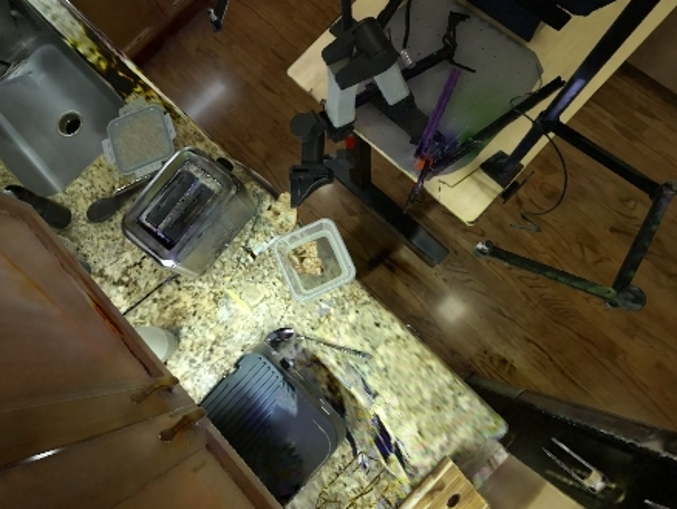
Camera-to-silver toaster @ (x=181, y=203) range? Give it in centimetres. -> About 108.2 centimetres from the camera.
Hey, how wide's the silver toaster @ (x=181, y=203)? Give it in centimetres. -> Looks like 29.3 centimetres.
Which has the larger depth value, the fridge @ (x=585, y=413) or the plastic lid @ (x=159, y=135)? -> That's the plastic lid.
